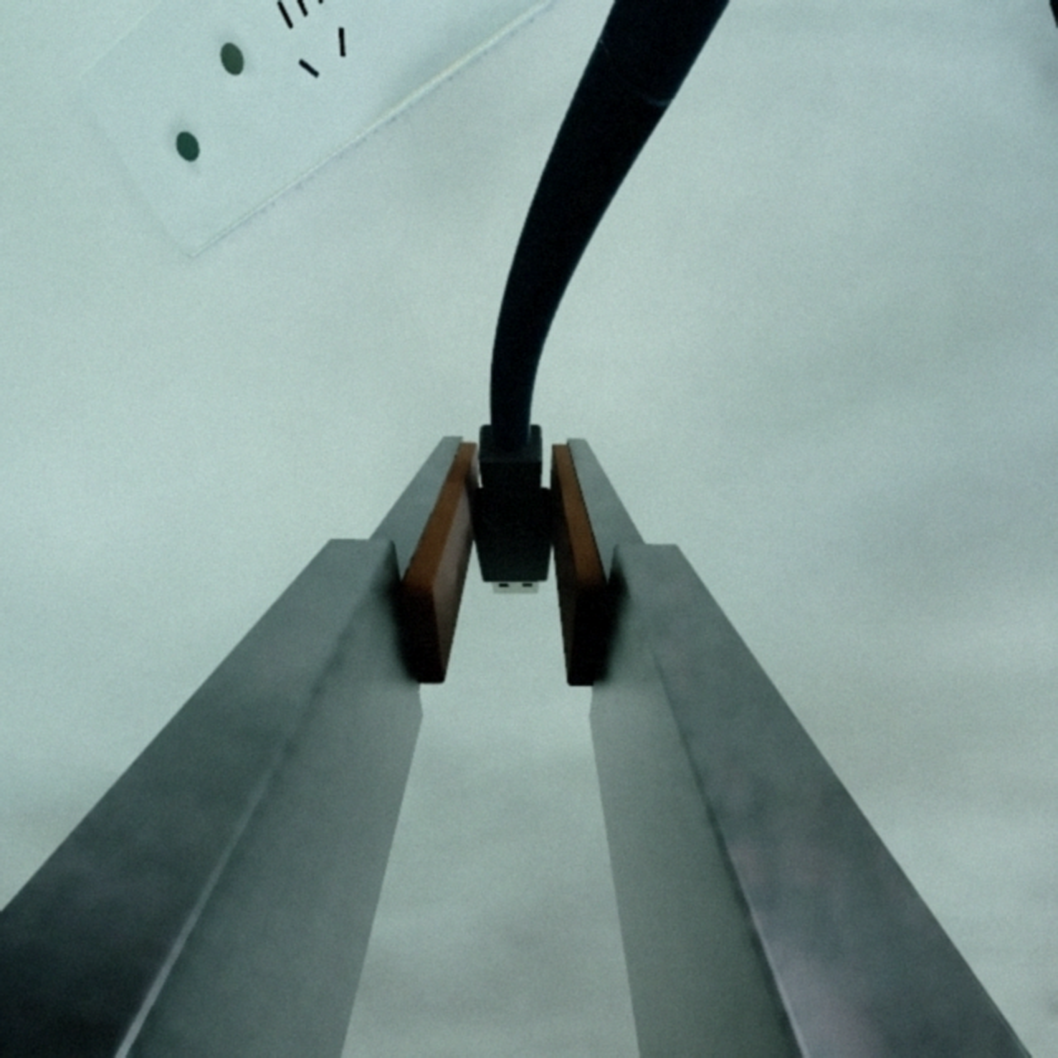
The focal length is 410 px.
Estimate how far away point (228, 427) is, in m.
0.192
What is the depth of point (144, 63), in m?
0.143
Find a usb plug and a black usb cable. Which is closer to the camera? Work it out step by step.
Usb plug: at (509, 475), depth ≈ 6.3 cm
Black usb cable: at (625, 81), depth ≈ 2.5 cm
Compare the depths: 2.5 < 6.3
Closer to the camera: black usb cable
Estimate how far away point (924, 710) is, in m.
0.213
